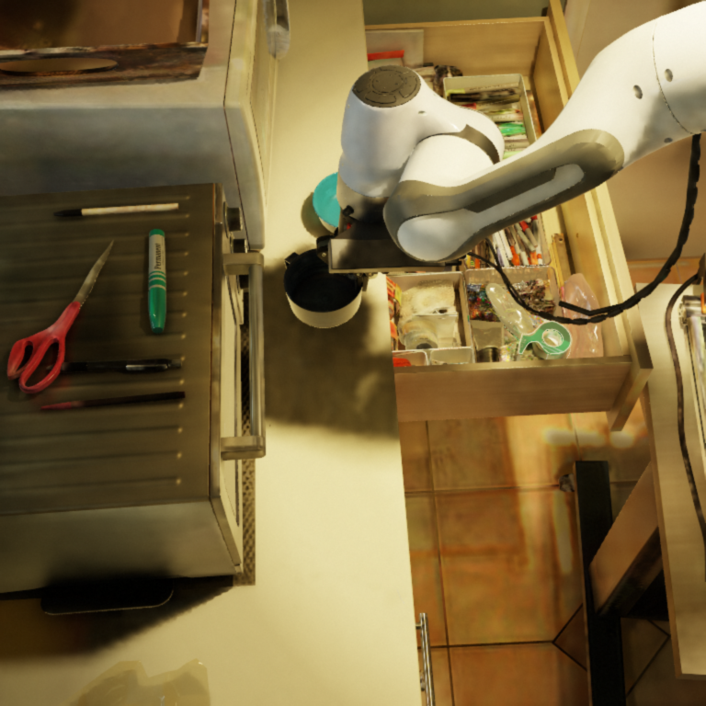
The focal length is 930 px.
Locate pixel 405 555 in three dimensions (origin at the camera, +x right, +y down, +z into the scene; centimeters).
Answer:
(6.5, 24.7, 112.9)

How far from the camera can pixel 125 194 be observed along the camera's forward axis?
1.111 metres

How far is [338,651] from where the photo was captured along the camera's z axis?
107.0 centimetres

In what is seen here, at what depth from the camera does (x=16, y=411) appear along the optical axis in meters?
0.956

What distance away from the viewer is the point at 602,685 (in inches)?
71.49

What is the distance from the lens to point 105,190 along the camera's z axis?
43.90 inches

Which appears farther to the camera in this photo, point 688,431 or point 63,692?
point 688,431

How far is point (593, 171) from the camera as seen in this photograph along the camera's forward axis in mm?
843

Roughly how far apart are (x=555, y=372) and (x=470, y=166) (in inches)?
19.66

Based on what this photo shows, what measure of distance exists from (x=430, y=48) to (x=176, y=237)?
91.5cm

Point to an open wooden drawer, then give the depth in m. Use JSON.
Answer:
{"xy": [462, 398], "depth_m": 1.418}

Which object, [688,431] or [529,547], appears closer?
[688,431]

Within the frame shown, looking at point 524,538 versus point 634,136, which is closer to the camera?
point 634,136

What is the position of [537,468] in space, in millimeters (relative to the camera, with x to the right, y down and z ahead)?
(438, 274, 2197)

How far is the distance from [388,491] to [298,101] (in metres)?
0.715

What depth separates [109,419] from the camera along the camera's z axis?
3.114ft

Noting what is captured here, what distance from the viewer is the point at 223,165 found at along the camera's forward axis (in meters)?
1.205

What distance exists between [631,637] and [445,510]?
1.585 ft
